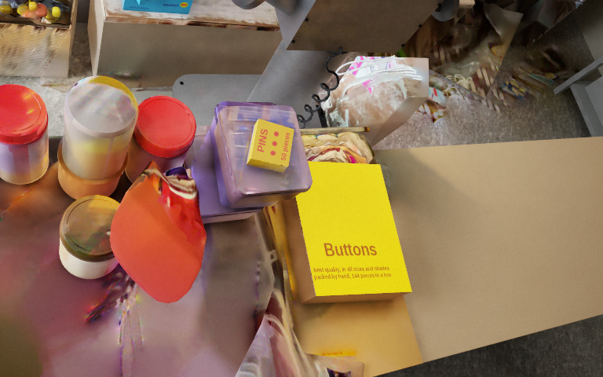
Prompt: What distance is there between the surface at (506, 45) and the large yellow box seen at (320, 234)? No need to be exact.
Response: approx. 2.0 m

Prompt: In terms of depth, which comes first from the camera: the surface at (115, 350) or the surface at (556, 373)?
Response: the surface at (115, 350)

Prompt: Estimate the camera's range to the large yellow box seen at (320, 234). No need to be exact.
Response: approx. 1.1 m

